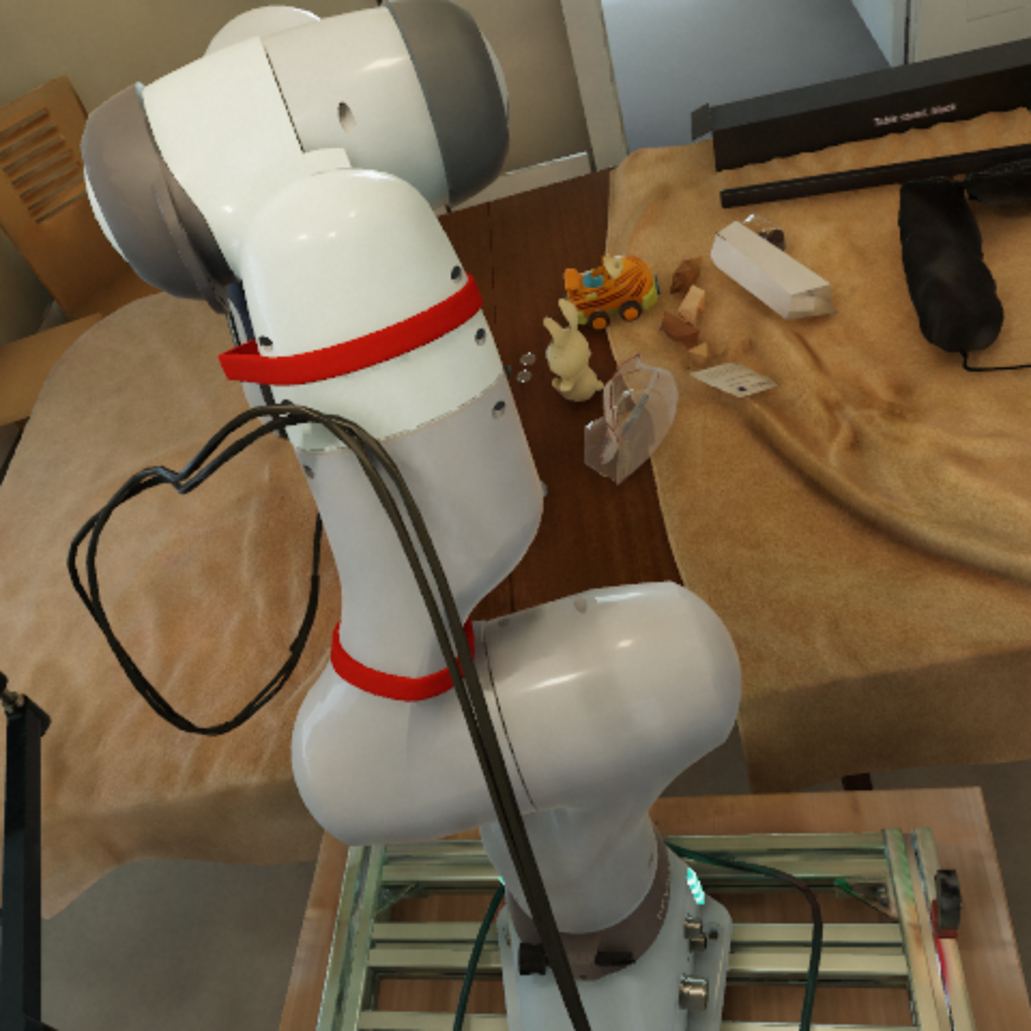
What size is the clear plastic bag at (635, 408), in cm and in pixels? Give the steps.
Actual size ≈ 13.8 cm
Opposite edges: (595, 470), (662, 369)
Size in pixels = √((662 − 595)² + (470 − 369)²) = 121 px
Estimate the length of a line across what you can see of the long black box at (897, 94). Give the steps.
Actual size ≈ 9.6 cm
Opposite edges: (892, 66), (905, 133)
Size in pixels = √((905 − 892)² + (133 − 66)²) = 68 px
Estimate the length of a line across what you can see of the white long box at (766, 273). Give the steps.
Actual size ≈ 17.1 cm
Opposite edges: (715, 238), (825, 313)
Size in pixels = √((825 − 715)² + (313 − 238)²) = 133 px
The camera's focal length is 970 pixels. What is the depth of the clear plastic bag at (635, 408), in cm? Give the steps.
Distance from the camera = focal length × actual size / size in pixels = 970 × 13.8 / 121 = 110.6 cm
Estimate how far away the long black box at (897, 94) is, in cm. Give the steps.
Distance from the camera = focal length × actual size / size in pixels = 970 × 9.6 / 68 = 136.9 cm
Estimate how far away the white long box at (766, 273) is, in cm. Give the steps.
Distance from the camera = focal length × actual size / size in pixels = 970 × 17.1 / 133 = 124.7 cm
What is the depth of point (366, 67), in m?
0.456
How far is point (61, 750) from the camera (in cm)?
108.7
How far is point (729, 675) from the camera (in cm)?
50.9
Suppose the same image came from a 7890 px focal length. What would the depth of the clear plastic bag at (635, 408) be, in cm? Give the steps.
Distance from the camera = focal length × actual size / size in pixels = 7890 × 13.8 / 121 = 899.9 cm
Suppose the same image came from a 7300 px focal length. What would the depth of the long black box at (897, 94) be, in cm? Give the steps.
Distance from the camera = focal length × actual size / size in pixels = 7300 × 9.6 / 68 = 1030.6 cm
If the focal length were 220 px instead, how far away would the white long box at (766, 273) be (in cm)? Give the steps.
Distance from the camera = focal length × actual size / size in pixels = 220 × 17.1 / 133 = 28.3 cm
